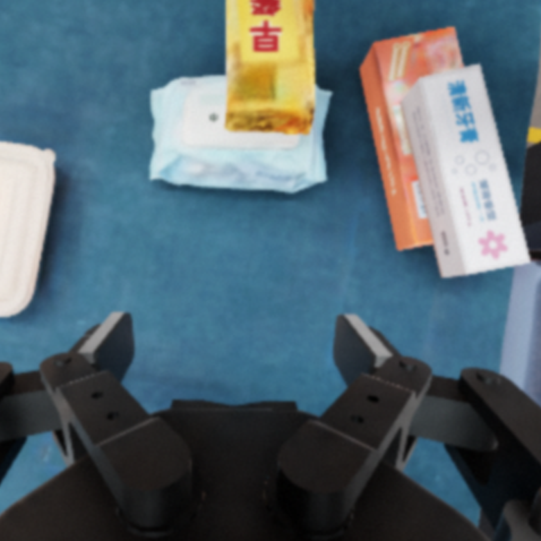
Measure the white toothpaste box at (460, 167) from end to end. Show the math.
Physical span: about 19.2 cm
Endpoints: (437, 73), (486, 270)
Apparent span = sqrt((486 - 437)^2 + (270 - 73)^2) = 203 px
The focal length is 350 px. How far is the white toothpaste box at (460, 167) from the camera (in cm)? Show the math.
Distance = focal length * physical span / apparent span = 350 * 19.2 / 203 = 33.1 cm
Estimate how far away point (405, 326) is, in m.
0.404
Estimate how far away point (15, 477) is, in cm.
40.9
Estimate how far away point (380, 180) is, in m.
0.412
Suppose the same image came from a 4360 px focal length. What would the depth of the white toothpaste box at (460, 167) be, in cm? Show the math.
Distance = focal length * physical span / apparent span = 4360 * 19.2 / 203 = 412.4 cm
